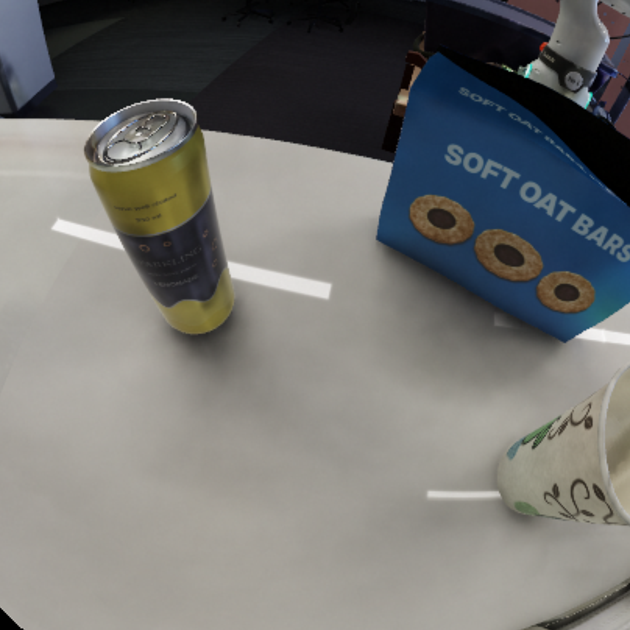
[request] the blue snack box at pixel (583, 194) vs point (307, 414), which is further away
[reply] point (307, 414)
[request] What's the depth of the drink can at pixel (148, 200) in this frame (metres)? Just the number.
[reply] 0.125
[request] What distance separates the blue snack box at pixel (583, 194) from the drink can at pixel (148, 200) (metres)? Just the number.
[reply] 0.214
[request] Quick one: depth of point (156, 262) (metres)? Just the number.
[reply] 0.160
